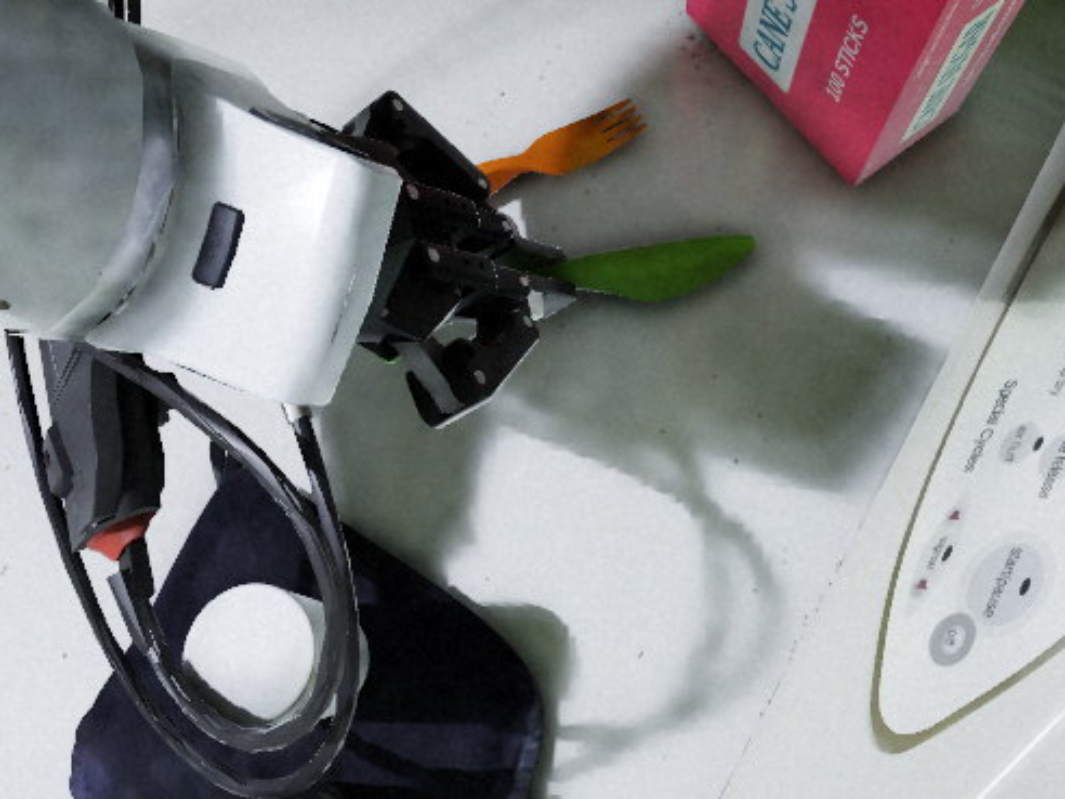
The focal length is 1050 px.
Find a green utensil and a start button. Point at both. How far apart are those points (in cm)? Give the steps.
Green utensil: pixel (641, 273), depth ≈ 45.7 cm
Start button: pixel (1018, 579), depth ≈ 33.3 cm
Difference across the image ≈ 14.6 cm
Depth difference = 45.7 - 33.3 = 12.4 cm
Straight-line distance = √(difference across the image² + depth difference²) = √(14.6² + 12.4²) = 19.2 cm
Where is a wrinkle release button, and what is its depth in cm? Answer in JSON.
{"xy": [1063, 457], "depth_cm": 35.1}
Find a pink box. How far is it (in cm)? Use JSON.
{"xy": [886, 3], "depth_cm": 38.1}
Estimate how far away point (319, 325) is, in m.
0.247
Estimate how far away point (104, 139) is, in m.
0.243
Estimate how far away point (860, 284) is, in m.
0.467
